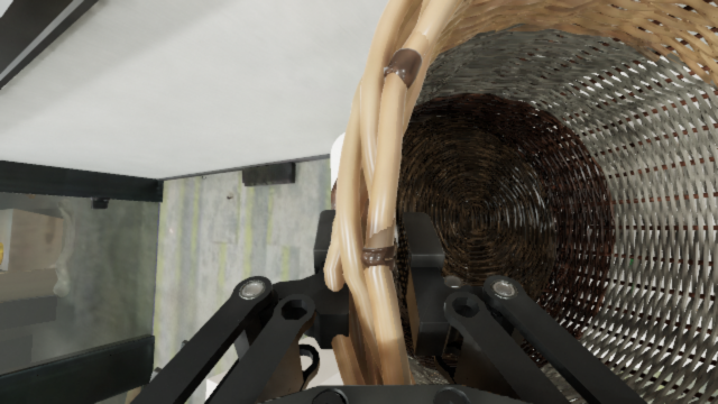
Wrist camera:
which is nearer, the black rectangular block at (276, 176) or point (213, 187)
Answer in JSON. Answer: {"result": "black rectangular block at (276, 176)"}
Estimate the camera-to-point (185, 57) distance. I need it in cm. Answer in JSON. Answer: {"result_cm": 62.4}
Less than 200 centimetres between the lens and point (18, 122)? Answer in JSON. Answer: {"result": true}
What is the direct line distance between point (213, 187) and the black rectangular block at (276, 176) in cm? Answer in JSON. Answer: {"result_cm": 55.2}
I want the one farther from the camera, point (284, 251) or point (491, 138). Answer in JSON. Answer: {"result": "point (284, 251)"}
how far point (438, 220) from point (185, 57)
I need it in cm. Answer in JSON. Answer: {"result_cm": 58.2}
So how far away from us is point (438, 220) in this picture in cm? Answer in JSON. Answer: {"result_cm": 36.0}
